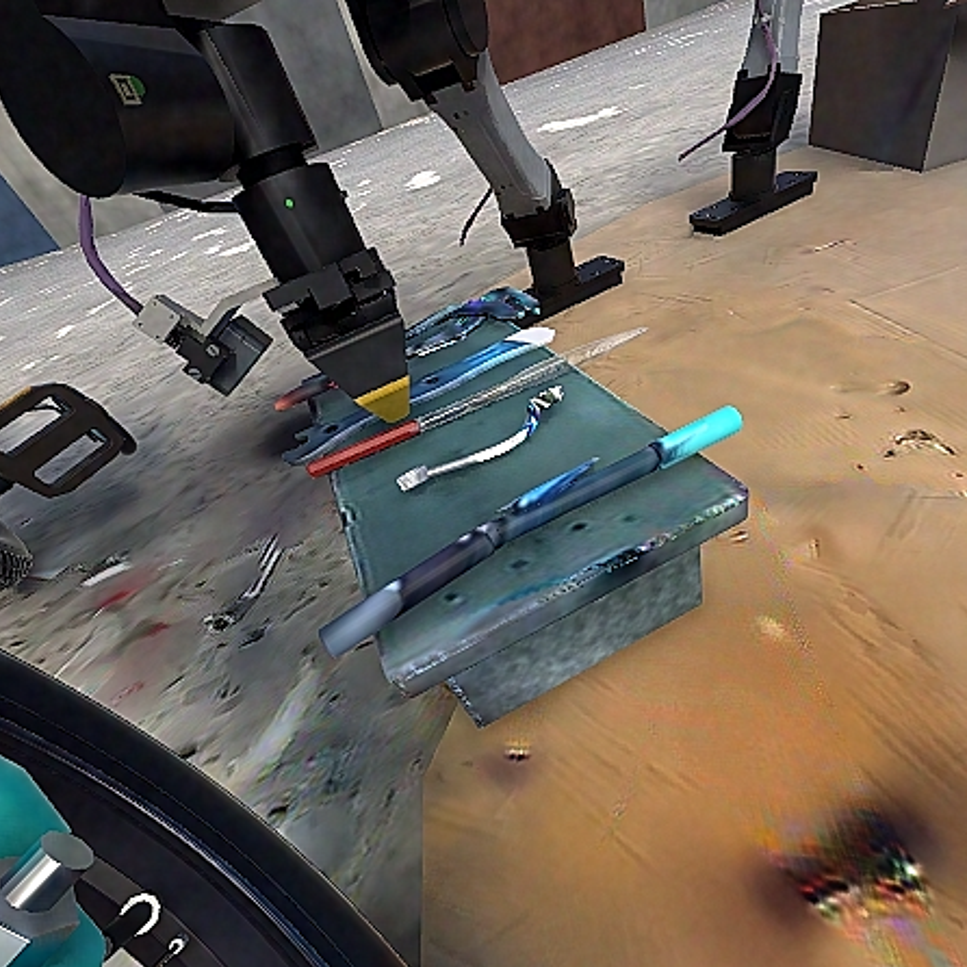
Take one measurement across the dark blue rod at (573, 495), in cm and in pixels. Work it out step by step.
Actual size: about 23.1 cm
Opposite edges: (321, 637), (730, 407)
Size in the image = sqrt((730 - 321)^2 + (637 - 407)^2) = 469 px
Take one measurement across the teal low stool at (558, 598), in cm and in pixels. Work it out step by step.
Actual size: about 18.7 cm
Opposite edges: (396, 691), (749, 491)
Size in the image = sqrt((749 - 396)^2 + (691 - 491)^2) = 406 px
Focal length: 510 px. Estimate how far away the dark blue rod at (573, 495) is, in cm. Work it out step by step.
Distance from the camera = focal length * actual size / size in the image = 510 * 23.1 / 469 = 25.1 cm
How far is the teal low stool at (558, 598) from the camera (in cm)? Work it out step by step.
Distance from the camera = focal length * actual size / size in the image = 510 * 18.7 / 406 = 23.5 cm
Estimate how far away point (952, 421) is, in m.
0.39
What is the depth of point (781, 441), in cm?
42.3
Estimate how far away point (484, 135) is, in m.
0.50
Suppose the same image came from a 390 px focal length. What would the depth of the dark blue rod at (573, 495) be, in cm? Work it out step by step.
Distance from the camera = focal length * actual size / size in the image = 390 * 23.1 / 469 = 19.2 cm
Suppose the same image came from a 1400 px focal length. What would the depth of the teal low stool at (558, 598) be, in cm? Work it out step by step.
Distance from the camera = focal length * actual size / size in the image = 1400 * 18.7 / 406 = 64.5 cm
